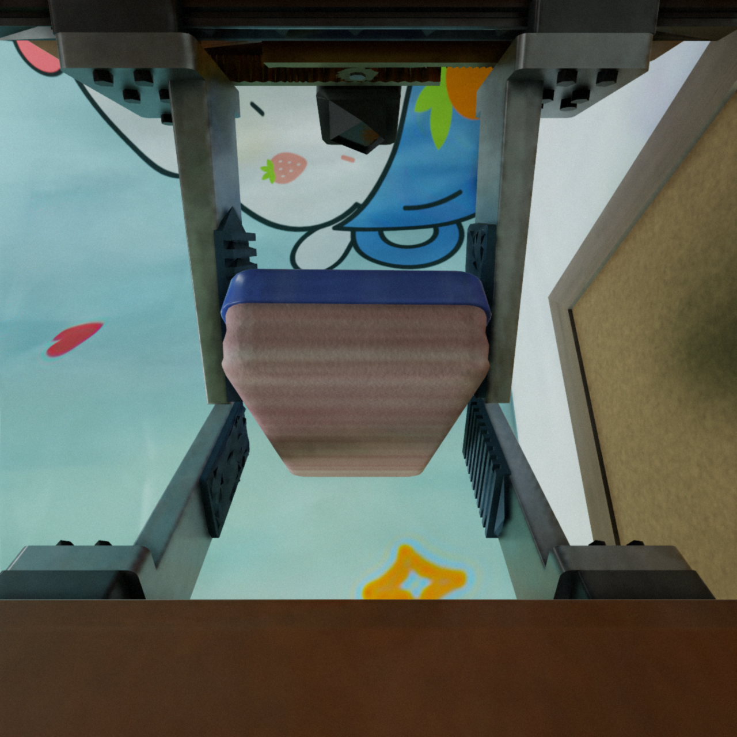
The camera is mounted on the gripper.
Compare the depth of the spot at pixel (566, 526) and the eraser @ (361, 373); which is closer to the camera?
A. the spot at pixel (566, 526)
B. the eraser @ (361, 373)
B
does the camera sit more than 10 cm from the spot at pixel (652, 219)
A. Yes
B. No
A
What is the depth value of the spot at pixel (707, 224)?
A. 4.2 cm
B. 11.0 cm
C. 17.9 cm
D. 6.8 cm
C
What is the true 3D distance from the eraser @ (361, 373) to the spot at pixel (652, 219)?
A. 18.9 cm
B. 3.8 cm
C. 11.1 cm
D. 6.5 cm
A
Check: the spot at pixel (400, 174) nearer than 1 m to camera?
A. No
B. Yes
B
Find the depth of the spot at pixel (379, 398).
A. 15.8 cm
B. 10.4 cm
B
